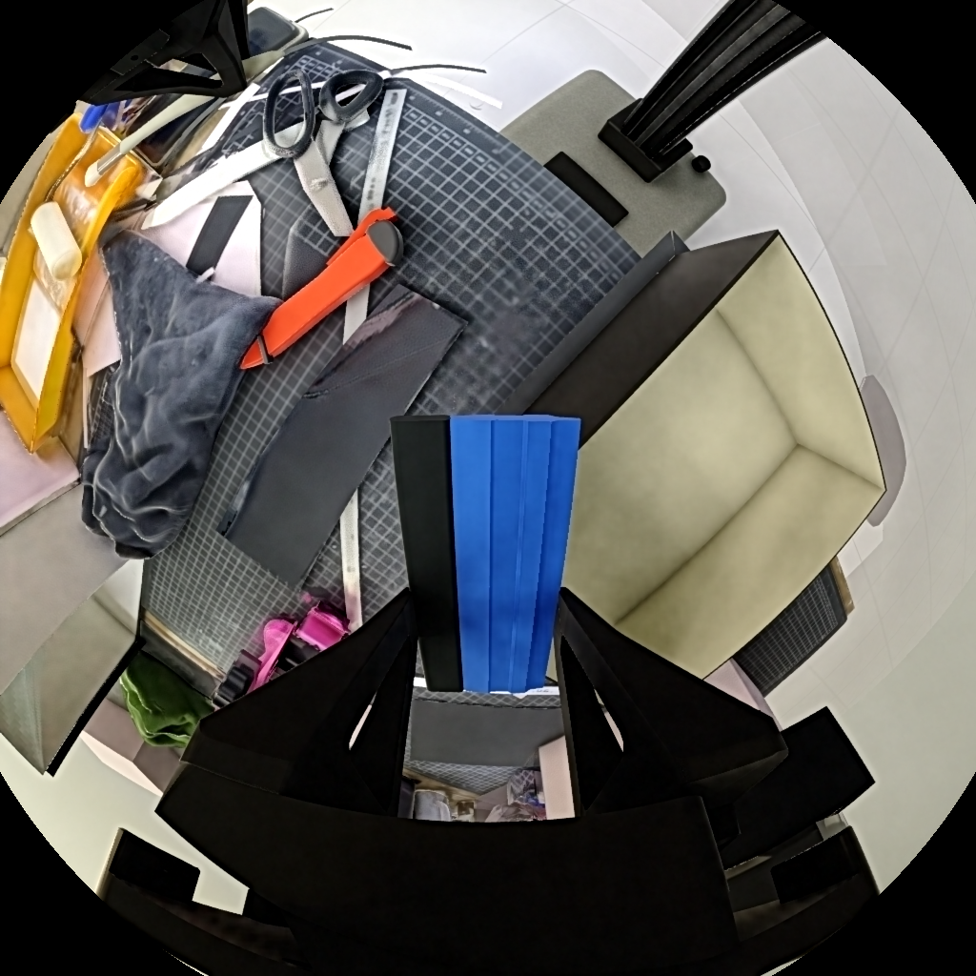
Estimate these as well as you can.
**What's the sideways correction so the jaws line up with the dark grey cloth @ x=132, y=462? Use a full sentence.**
The left/right gap between the gripper fingers and the dark grey cloth @ x=132, y=462 measures 0.269 m left.

**Exercise: find the lateral displacement from the fingertips to the off-white strip @ x=226, y=169. Use a full sentence.**
The TCP must translate sideways to align with the off-white strip @ x=226, y=169, by 0.185 m left.

**Quick one: lateral offset from the jaws to the dark grey sheet @ x=294, y=533? Use a full sentence.**
Laterally, the dark grey sheet @ x=294, y=533 lies away from the gripper tips by 0.151 m left.

**My camera shows the off-white strip @ x=226, y=169; should I move up or down in this frame to point straight at it? Use a full sentence.**
To face the off-white strip @ x=226, y=169 head-on, the arm should shift in its camera frame up.

**What distance is the dark grey sheet @ x=294, y=533 from the camera at? Use a full sentence.**
Relative to the camera, the dark grey sheet @ x=294, y=533 sits at a depth of 0.281 m.

